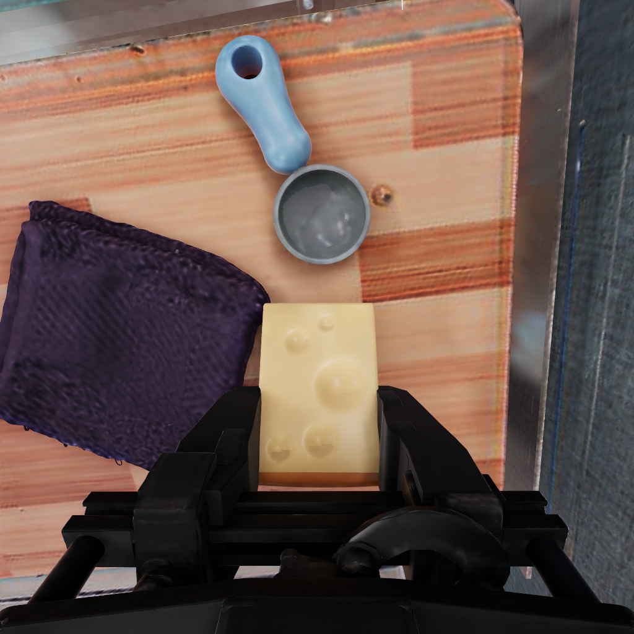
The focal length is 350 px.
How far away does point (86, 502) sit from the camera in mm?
76

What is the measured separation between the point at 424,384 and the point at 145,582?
0.138m

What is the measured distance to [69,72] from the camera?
13.3 cm

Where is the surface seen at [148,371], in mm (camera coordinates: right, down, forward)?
(-75, 24, 155)

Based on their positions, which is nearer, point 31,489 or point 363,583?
point 363,583

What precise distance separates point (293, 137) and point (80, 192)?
0.093m

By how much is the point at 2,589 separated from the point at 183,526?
0.784ft

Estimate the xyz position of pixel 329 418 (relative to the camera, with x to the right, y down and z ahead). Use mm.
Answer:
(4, 31, 108)

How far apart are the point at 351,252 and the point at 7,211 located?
0.478 ft

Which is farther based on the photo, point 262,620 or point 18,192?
point 18,192

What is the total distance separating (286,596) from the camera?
0.051m

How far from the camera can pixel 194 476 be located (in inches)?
2.72

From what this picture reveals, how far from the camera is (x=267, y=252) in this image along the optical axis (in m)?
0.152

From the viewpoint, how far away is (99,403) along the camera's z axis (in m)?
0.159

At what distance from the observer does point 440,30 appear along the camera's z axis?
5.07 inches

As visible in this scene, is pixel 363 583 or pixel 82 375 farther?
pixel 82 375

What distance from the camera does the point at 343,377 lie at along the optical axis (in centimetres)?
11.4
